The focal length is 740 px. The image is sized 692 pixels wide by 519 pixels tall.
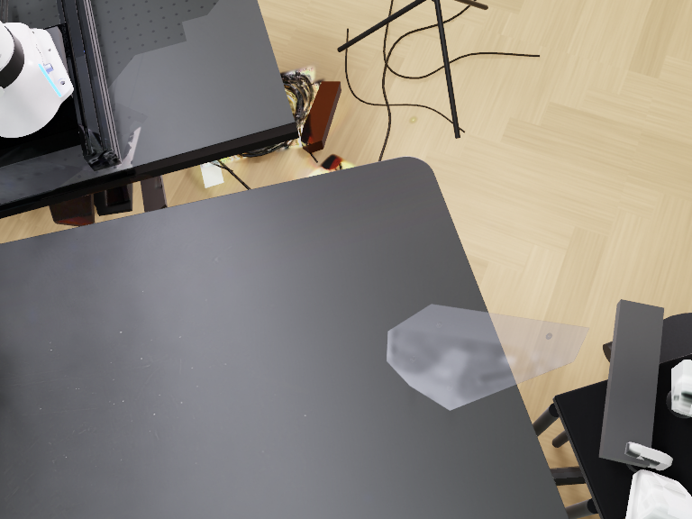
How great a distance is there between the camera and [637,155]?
6.905ft

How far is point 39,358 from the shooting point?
47.38 inches

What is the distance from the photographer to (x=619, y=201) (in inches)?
80.89

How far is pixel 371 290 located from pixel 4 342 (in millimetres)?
610

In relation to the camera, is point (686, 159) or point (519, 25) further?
point (519, 25)

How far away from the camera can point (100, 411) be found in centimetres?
116.3

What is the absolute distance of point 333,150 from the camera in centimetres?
217.9

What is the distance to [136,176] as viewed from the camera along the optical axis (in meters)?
1.306

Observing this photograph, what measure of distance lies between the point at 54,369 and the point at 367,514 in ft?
1.805

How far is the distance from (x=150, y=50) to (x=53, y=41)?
17.0 centimetres

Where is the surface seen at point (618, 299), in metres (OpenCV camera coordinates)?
(0.718, 0.106, 1.948)

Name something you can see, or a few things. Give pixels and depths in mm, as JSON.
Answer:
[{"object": "translucent flat sheet", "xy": [456, 345], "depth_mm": 1151}]

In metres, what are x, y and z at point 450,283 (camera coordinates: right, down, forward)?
(0.169, 0.039, 1.204)

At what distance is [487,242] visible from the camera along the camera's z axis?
2.035 meters

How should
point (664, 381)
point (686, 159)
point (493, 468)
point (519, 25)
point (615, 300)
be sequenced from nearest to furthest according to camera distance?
point (493, 468)
point (664, 381)
point (615, 300)
point (686, 159)
point (519, 25)

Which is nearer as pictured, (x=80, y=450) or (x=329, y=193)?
(x=80, y=450)

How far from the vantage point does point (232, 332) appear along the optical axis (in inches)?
47.15

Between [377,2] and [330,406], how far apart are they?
1.628m
